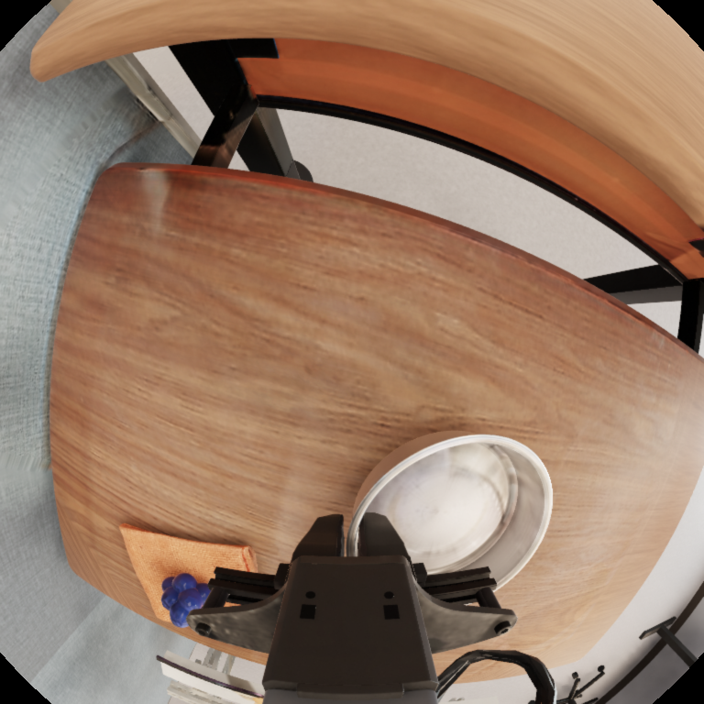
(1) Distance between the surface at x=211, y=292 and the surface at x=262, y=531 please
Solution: approx. 150 mm
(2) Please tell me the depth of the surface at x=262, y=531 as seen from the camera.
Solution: approx. 176 mm
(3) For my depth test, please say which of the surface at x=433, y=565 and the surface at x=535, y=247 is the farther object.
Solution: the surface at x=535, y=247
